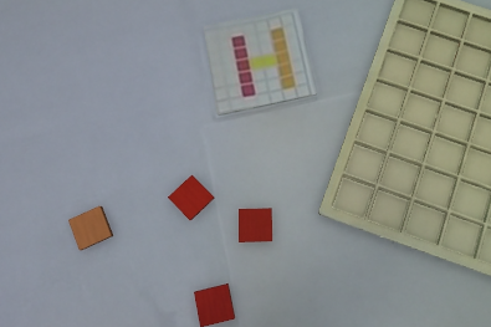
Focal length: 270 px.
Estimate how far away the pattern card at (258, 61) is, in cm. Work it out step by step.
Actual size ≈ 8.5 cm
Edges: (210, 71), (308, 51)
Size in the image = √((308 − 210)² + (71 − 51)²) = 100 px
Distance from the camera = focal length × actual size ÷ size in the image = 270 × 8.5 ÷ 100 = 22.9 cm
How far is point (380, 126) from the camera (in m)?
0.220
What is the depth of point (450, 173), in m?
0.213
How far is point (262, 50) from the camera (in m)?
0.230
